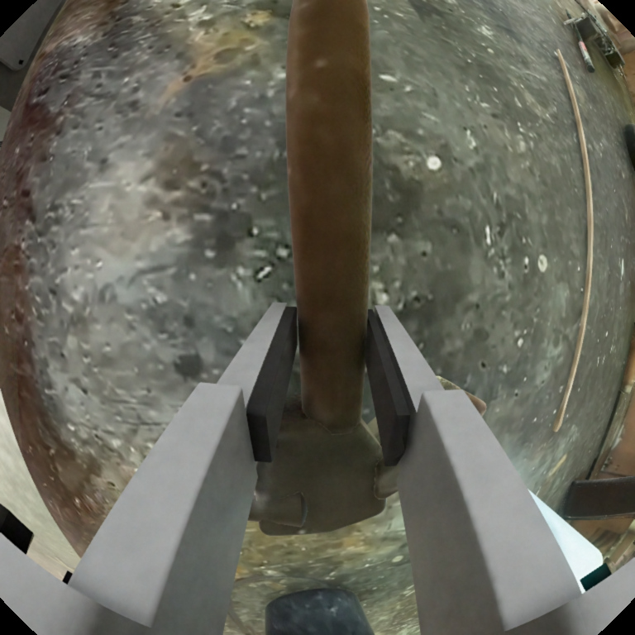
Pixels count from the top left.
Depth to the thin pale wooden stick at (583, 145), please.
Answer: The thin pale wooden stick at (583, 145) sits 13.7 centimetres from the camera.
Depth to the point at (273, 522), please.
Answer: The point at (273, 522) sits 8.1 centimetres from the camera.
Depth to the point at (279, 443), please.
Answer: The point at (279, 443) sits 7.7 centimetres from the camera.
